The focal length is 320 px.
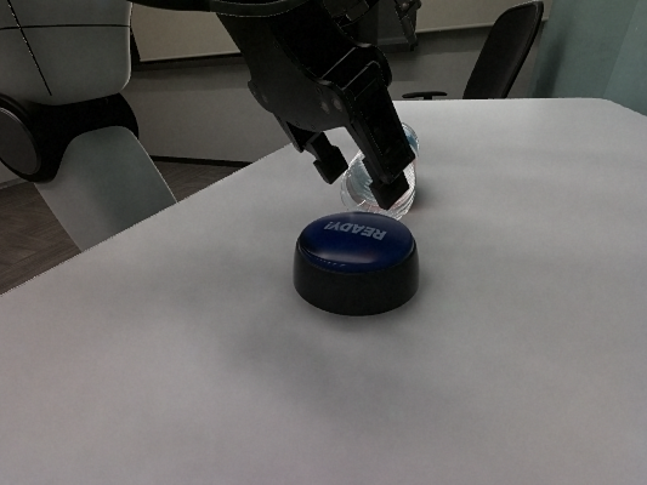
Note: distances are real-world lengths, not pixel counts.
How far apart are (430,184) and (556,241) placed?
149 mm

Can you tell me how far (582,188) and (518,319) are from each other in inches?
9.60

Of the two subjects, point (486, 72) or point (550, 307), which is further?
point (486, 72)

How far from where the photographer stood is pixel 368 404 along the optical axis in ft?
0.479

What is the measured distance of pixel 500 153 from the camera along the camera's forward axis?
0.470m

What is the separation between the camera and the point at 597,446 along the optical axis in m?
0.128

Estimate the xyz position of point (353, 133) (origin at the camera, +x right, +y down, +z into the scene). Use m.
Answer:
(0.013, -0.047, 0.141)

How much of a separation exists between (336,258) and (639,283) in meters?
0.193

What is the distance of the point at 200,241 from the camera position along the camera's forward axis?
286 mm

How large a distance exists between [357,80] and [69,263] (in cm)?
27.8

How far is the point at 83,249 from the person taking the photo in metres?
0.500

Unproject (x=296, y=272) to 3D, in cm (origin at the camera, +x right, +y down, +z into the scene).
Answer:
(-1.8, 1.9, 21.0)

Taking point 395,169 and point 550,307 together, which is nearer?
point 395,169

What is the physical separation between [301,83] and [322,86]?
0.048 feet

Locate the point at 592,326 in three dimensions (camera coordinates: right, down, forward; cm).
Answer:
(14.6, 4.6, 18.0)

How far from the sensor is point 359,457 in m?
0.127

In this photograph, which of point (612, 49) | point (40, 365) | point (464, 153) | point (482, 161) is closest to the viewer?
point (40, 365)

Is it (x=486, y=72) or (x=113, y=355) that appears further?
(x=486, y=72)

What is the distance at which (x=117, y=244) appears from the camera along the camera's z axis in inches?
11.40

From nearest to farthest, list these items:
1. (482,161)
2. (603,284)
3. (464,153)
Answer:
(603,284) < (482,161) < (464,153)

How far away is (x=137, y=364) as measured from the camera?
6.70 inches

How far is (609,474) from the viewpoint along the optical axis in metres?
0.120
